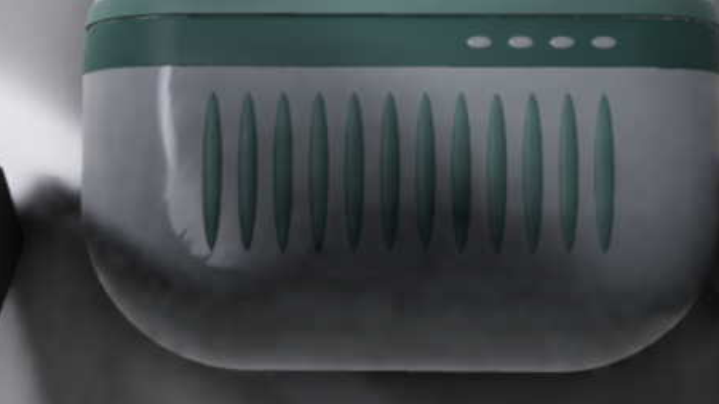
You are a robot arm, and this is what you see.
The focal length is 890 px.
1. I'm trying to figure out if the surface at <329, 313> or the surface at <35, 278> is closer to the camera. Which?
The surface at <329, 313>.
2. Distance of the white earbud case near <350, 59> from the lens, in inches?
2.9 in.
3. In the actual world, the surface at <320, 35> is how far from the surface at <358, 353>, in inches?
1.1 in.
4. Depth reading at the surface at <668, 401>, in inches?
3.9 in.
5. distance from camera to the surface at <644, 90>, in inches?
3.0 in.
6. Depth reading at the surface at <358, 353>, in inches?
3.1 in.
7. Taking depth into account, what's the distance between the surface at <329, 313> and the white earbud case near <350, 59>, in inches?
0.8 in.
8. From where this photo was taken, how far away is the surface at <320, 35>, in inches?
2.9 in.
